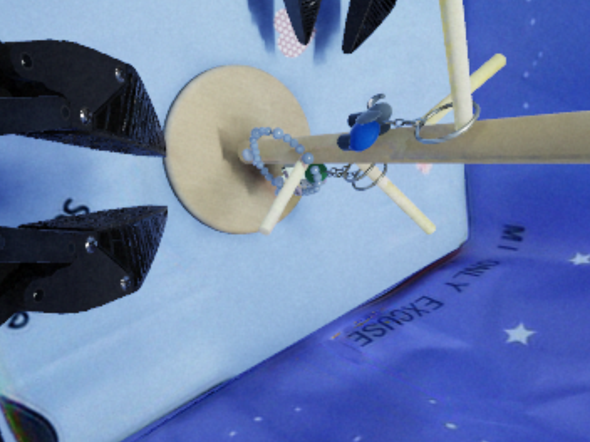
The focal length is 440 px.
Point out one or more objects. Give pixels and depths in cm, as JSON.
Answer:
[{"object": "elephant charm keychain", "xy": [361, 134], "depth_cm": 23.4}]

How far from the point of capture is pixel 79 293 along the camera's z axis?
12.5cm

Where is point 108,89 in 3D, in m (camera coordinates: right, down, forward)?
(-0.059, -0.040, 0.138)

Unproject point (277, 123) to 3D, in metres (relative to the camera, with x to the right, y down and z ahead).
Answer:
(-0.018, -0.084, 0.391)

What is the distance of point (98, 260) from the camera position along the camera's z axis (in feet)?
0.44

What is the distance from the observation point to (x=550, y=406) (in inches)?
12.21

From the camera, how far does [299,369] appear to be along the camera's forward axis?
0.40 metres

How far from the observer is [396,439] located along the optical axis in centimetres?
27.5

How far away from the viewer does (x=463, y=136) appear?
0.20 meters

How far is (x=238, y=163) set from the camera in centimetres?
37.2

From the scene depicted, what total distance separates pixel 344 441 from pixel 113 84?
0.25m

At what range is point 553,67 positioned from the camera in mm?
452
